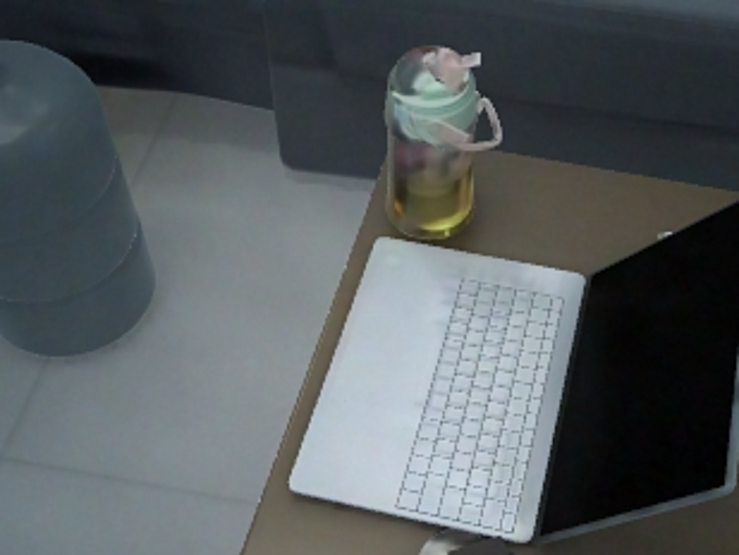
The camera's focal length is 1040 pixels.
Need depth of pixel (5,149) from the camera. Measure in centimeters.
133.7
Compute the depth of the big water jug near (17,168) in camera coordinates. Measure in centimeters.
134.3
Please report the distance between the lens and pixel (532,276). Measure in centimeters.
111.6
